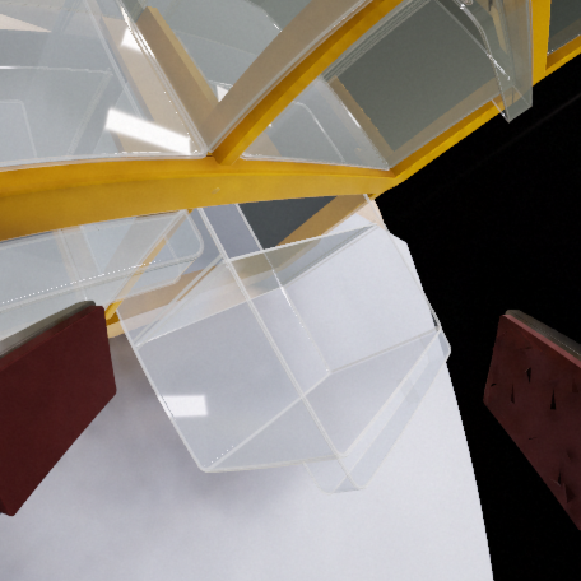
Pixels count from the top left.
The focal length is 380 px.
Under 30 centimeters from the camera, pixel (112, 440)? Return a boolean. true
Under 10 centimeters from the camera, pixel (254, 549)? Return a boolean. false
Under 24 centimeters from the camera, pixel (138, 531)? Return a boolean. true
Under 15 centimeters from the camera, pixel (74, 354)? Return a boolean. true
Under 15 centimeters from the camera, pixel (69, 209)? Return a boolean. true
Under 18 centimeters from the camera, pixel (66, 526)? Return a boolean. true
